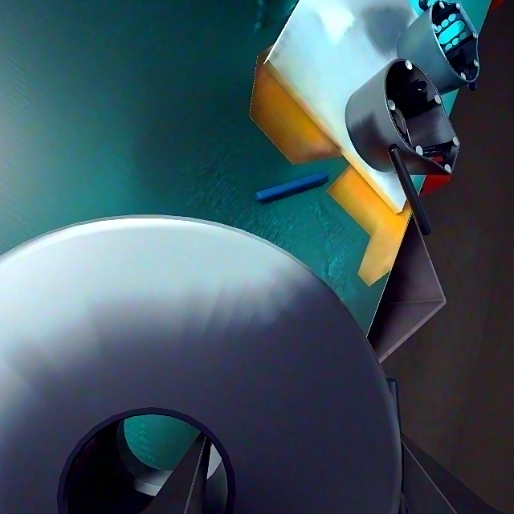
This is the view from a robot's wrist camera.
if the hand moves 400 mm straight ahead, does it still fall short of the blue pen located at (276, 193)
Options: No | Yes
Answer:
No
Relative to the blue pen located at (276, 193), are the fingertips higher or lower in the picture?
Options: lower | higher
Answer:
lower
